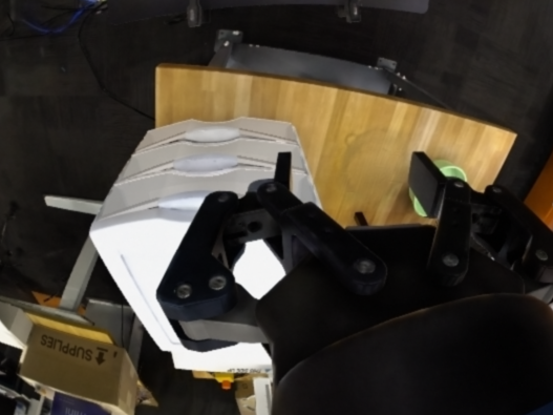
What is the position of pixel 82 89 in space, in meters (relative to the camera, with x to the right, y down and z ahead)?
(-0.912, -0.513, 1.090)

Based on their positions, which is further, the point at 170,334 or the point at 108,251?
the point at 170,334

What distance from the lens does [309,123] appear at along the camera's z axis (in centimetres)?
56.0

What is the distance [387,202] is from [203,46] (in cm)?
93.0

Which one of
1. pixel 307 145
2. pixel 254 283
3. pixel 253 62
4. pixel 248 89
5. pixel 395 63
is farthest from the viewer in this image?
pixel 395 63

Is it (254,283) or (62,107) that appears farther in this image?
(62,107)

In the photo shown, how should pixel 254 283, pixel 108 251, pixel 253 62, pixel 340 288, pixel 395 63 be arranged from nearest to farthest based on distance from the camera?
pixel 340 288, pixel 108 251, pixel 254 283, pixel 253 62, pixel 395 63

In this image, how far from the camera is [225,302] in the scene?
0.253 feet

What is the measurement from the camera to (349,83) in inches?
45.29

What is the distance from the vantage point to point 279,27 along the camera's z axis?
3.382 feet

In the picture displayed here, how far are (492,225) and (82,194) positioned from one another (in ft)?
5.941

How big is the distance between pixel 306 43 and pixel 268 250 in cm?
104.9

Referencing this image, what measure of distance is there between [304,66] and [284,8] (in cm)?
25.6

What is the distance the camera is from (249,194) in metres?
0.127

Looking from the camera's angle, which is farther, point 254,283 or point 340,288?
point 254,283

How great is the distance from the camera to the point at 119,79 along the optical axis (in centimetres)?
109.1

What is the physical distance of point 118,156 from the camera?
132.8 centimetres

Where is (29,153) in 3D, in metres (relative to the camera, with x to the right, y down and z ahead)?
(-1.399, -0.253, 1.247)

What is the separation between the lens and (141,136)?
1276 mm

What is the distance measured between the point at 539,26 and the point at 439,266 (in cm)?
200.4

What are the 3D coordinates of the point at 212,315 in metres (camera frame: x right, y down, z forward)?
(-0.018, 0.030, 0.078)

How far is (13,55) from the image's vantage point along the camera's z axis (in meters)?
0.901

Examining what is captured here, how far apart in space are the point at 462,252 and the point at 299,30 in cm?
121.1
